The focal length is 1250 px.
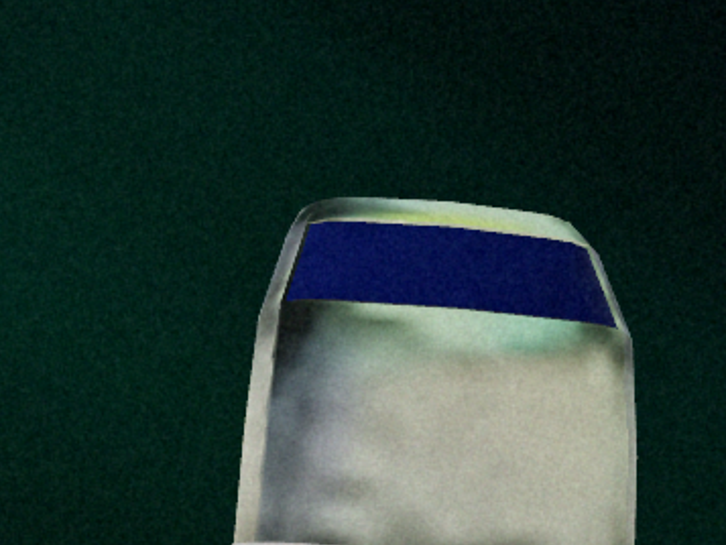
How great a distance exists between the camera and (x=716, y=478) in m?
0.167

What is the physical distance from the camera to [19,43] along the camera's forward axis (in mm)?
190

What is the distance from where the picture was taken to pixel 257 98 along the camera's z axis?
0.187 meters

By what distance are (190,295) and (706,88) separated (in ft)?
0.274

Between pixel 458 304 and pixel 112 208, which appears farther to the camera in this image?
pixel 112 208

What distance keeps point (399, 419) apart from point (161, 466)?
0.293 ft

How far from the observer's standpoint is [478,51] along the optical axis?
19.1 cm

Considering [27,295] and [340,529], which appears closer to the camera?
[340,529]

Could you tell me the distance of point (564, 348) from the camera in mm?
85

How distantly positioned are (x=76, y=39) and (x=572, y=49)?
0.076 m

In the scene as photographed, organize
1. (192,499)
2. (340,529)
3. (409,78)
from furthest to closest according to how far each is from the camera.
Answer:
(409,78), (192,499), (340,529)

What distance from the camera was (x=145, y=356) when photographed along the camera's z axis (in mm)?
171

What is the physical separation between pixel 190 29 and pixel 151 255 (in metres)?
0.038

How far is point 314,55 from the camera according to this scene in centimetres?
19.0

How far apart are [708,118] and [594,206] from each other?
0.023 m

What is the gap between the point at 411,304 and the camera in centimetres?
8.5

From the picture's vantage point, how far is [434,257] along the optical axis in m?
0.089

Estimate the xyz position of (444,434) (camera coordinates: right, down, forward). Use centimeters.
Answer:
(0.5, 1.1, 8.2)

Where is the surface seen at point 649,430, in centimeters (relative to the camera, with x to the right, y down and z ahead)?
(3.9, 2.1, 16.9)

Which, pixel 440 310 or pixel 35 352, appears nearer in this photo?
pixel 440 310

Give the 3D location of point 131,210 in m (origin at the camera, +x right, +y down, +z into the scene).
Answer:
(-0.034, -0.009, 0.179)

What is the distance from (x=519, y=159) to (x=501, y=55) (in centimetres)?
1.8

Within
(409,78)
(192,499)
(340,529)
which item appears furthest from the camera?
(409,78)
